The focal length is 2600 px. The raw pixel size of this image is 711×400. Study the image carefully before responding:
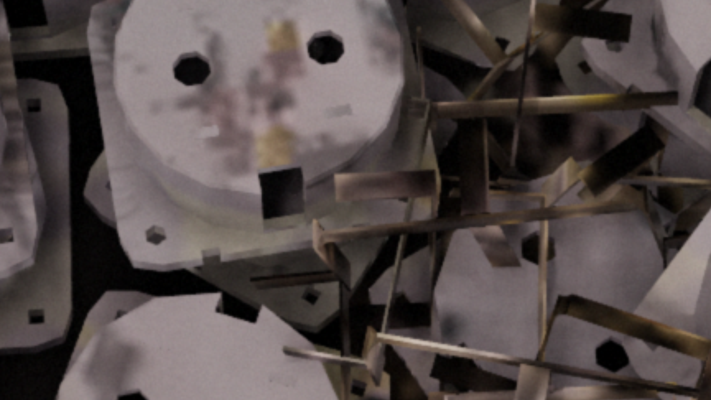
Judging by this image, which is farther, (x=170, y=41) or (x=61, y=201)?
(x=61, y=201)

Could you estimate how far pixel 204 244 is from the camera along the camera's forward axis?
37.2cm

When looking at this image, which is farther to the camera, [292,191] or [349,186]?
[292,191]

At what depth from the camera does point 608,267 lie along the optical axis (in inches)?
14.73

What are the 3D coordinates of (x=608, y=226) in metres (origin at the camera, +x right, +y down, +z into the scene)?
(0.037, 0.004, 0.377)

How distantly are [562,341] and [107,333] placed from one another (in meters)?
0.065

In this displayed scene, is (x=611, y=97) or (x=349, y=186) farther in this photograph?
(x=611, y=97)

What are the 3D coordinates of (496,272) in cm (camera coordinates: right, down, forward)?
(2.0, 1.0, 37.4)

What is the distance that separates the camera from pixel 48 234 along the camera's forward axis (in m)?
0.393

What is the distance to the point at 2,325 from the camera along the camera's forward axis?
0.387 meters

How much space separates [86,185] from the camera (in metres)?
0.396

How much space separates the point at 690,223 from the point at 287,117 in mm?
66

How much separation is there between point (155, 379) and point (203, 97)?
0.040 metres

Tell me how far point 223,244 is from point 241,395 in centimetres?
2.2

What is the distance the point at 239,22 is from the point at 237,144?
0.019 meters

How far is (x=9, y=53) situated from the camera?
0.384 metres

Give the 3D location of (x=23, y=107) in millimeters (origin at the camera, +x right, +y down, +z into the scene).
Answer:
(-51, -14, 401)

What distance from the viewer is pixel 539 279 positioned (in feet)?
1.219

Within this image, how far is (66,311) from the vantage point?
1.272 ft

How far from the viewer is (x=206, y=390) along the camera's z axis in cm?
36.6

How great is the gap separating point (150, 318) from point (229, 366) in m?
0.013
